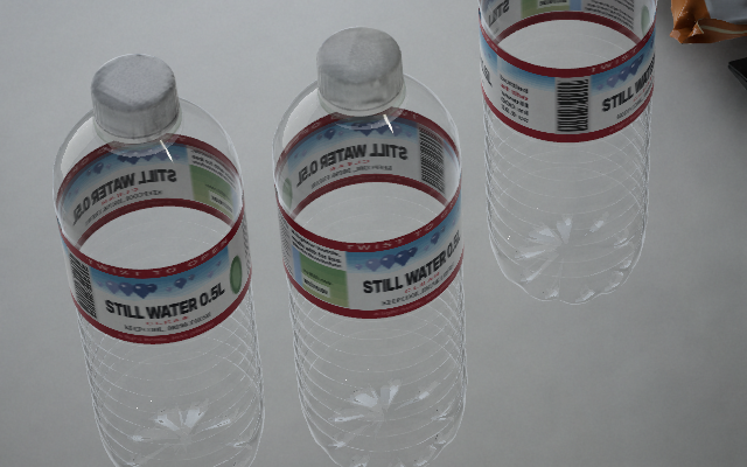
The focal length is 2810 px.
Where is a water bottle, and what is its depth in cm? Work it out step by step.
Pixel: (535, 107)
Edges: (484, 152), (650, 152)
Size in pixels = 650 − 484 = 166 px
True size ≈ 6.2 cm
Depth = focal length × true size / size in pixels = 2810 × 6.2 / 166 = 105.0 cm
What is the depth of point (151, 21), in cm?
121.9
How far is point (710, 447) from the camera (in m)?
1.052
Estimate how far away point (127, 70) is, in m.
0.920
